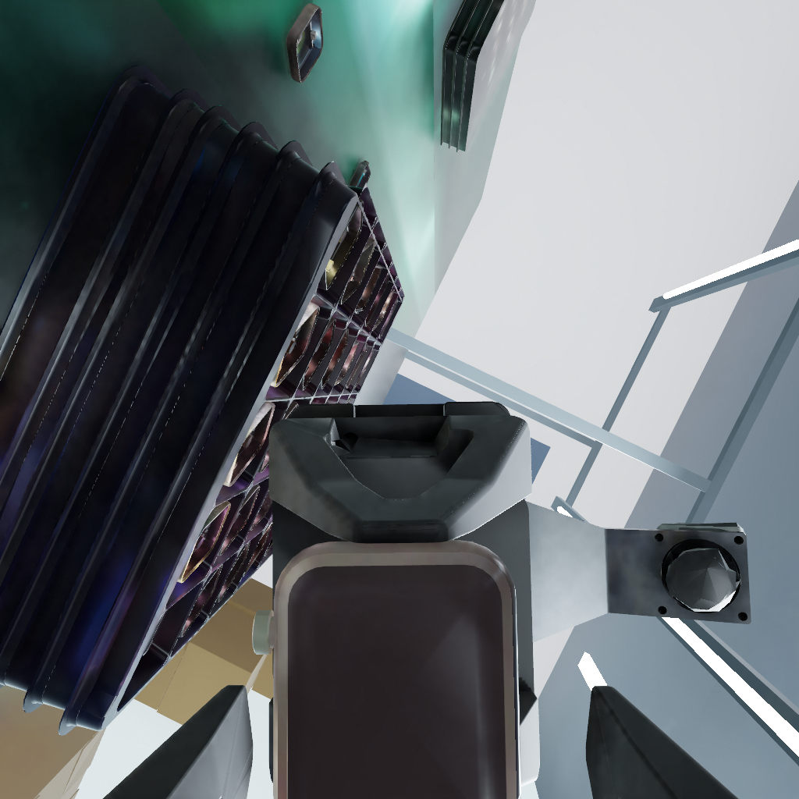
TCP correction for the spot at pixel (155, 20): left: 122 millimetres, then up: 136 millimetres
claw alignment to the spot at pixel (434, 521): right: 2 millimetres, then up: 26 millimetres
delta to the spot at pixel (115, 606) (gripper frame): left: 139 millimetres, then down: 120 millimetres, then forward: 181 millimetres
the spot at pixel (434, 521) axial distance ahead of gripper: 14 millimetres
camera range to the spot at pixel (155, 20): 318 millimetres
